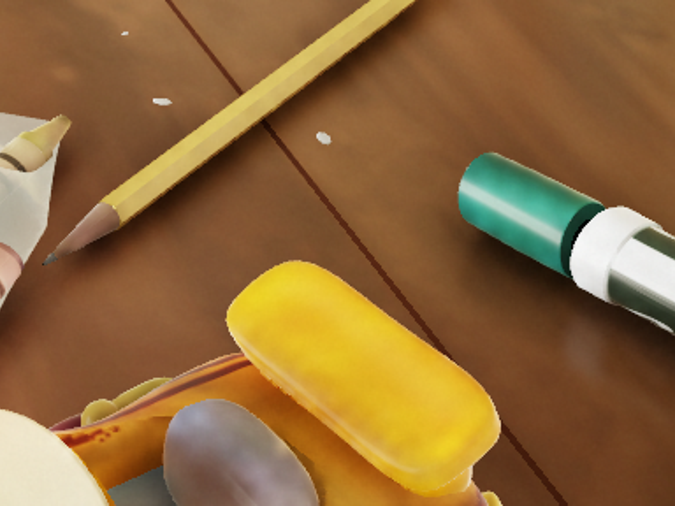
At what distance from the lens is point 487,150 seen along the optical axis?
17.11 inches

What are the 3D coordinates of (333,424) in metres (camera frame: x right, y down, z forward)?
(-0.001, 0.024, 0.275)

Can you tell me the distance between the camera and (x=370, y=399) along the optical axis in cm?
27.3

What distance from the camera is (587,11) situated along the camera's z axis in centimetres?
48.4

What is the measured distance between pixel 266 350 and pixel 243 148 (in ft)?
0.510

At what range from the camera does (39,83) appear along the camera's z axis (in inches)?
18.00

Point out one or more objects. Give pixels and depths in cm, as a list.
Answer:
- yellow pencil (387, 11): 47.3 cm
- dry erase marker (619, 273): 37.6 cm

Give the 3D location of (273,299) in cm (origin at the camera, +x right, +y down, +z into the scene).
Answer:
(-0.9, 0.7, 29.0)

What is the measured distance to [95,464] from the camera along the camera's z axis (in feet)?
0.941

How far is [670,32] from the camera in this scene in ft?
1.560

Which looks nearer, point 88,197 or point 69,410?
point 69,410

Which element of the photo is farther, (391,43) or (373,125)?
(391,43)

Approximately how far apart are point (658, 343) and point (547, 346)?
0.071 ft

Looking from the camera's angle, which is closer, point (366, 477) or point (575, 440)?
point (366, 477)

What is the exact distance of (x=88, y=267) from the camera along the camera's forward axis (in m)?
0.400

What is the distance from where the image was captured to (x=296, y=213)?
41.5 centimetres

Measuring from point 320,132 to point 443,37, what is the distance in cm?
5.1

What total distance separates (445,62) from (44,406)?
147mm
